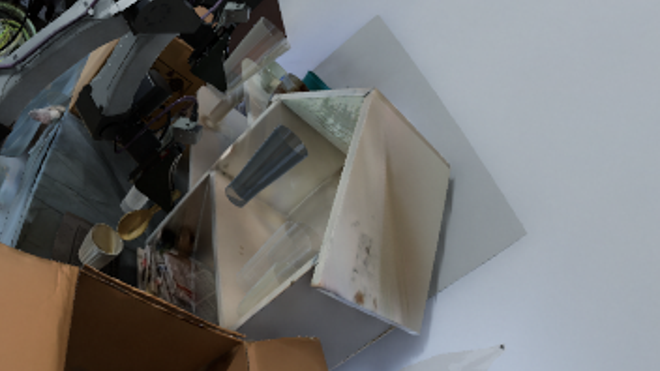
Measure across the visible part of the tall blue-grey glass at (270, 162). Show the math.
True size ≈ 18.2 cm
Edge pixels: (231, 202), (296, 136)
Apparent size = √((296 − 231)² + (202 − 136)²) = 93 px
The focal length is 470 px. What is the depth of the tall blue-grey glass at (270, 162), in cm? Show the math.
Depth = focal length × true size / apparent size = 470 × 18.2 / 93 = 92.0 cm
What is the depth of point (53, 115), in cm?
92.6
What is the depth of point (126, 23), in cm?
45.3
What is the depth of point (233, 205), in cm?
88.8
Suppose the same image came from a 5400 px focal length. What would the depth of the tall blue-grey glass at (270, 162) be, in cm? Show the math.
Depth = focal length × true size / apparent size = 5400 × 18.2 / 93 = 1056.8 cm
